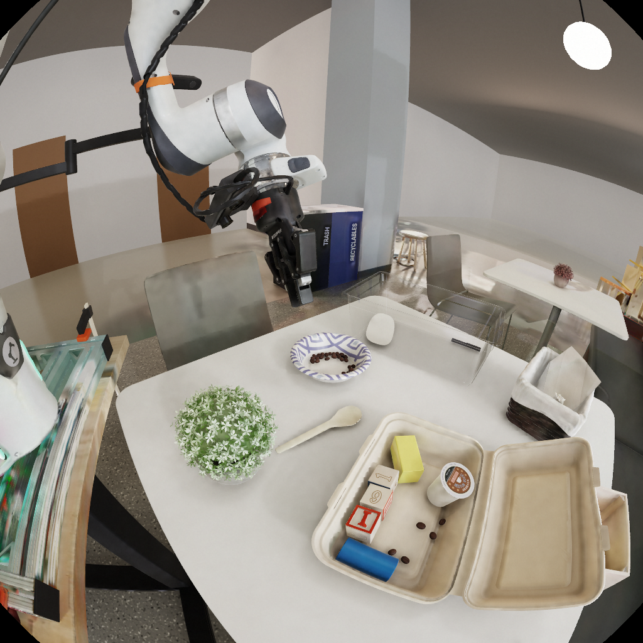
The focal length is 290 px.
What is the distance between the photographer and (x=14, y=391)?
19.7 centimetres

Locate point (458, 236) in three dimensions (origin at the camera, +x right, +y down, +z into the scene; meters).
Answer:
(0.940, -0.583, 1.811)

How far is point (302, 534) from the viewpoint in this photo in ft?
0.904

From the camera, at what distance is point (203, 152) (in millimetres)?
322

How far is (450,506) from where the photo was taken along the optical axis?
0.296m

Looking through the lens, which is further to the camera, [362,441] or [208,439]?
[362,441]

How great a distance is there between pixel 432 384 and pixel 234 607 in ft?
1.579

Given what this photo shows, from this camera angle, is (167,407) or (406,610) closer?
(406,610)

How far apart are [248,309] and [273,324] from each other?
1.075 m

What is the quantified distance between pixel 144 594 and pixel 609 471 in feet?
4.222

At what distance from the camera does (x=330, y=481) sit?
0.344m

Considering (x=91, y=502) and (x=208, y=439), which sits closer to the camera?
(x=208, y=439)

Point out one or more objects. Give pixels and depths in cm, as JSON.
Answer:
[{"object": "patterned bowl", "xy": [334, 375], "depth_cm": 48.3}, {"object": "green plant", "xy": [219, 453], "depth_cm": 27.8}, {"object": "lined basket", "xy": [524, 399], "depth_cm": 39.1}, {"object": "blue cylinder", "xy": [356, 552], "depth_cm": 23.1}, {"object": "clear plastic bin", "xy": [380, 320], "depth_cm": 57.1}]

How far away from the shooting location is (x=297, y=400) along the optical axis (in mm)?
479

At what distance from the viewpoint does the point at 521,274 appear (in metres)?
1.279

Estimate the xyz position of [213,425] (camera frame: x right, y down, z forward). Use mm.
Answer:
(-112, 107, 277)

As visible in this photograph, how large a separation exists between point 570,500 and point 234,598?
0.391 metres

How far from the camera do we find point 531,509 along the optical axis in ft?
0.774
